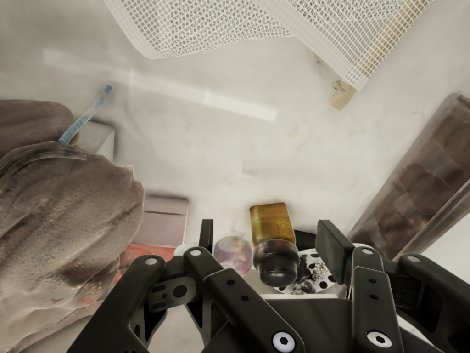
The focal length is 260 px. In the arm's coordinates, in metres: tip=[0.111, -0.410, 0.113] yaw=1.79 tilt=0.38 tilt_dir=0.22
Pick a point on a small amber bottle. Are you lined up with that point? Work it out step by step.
Small amber bottle: pixel (273, 228)
Spot straight below the gripper: (249, 152)
Gap right in the picture ~ 0.028 m
Gap up in the picture ~ -0.068 m
Picture right, in the arm's axes = (cos(yaw), sin(yaw)) = (cos(1.79), sin(1.79)) = (-0.217, 0.976)
Picture up, in the arm's axes = (-sin(yaw), cos(yaw)) = (-0.976, -0.217)
Move = gap right * picture right + gap up * picture up = 0.028 * (-0.217, 0.976) + (-0.068) * (-0.976, -0.217) = (0.060, 0.042) m
New position = tip + move = (0.111, -0.410) + (0.060, 0.042) = (0.171, -0.368) m
Distance to move = sqrt(0.060**2 + 0.042**2) = 0.073 m
Lined up (within 0.02 m)? 0.073 >= 0.02, so no
